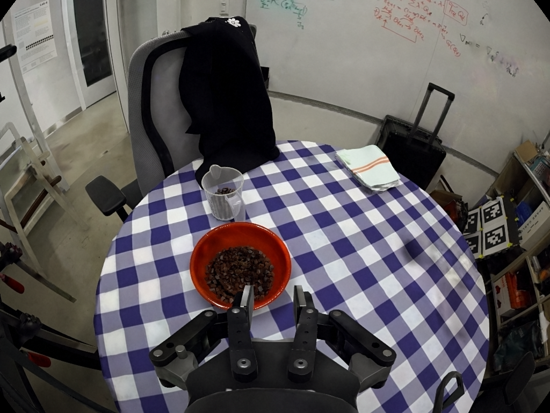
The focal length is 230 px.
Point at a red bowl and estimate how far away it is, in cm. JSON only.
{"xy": [260, 234], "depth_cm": 40.6}
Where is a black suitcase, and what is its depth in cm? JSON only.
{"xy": [415, 146], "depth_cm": 113.0}
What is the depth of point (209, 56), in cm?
41.0
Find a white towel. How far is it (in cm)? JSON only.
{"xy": [366, 166], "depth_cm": 62.2}
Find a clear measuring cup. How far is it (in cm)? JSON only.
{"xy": [223, 209], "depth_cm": 44.0}
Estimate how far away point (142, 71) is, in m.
0.329
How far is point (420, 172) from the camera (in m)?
1.227
